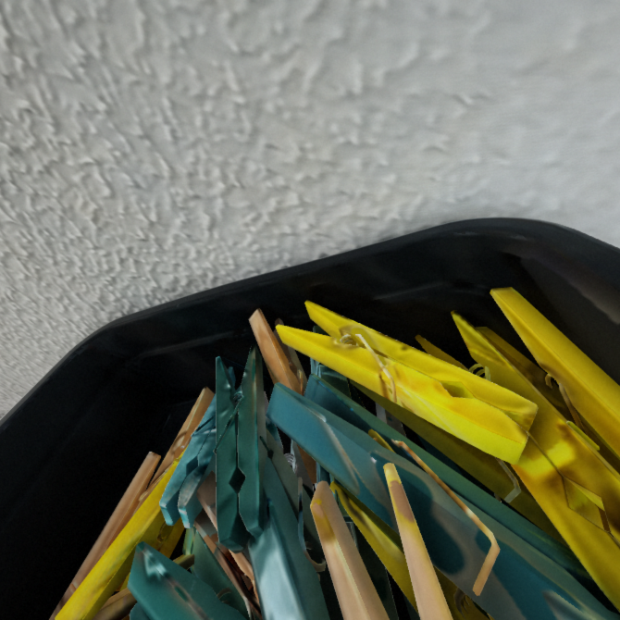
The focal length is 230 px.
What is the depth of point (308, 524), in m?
0.059
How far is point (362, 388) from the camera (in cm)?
9.1
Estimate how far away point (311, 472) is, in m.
0.085
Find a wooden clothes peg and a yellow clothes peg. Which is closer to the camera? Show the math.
Wooden clothes peg: pixel (363, 613), depth ≈ 3.4 cm
Yellow clothes peg: pixel (461, 390), depth ≈ 6.0 cm
Comparison: 3.4 < 6.0
Answer: wooden clothes peg
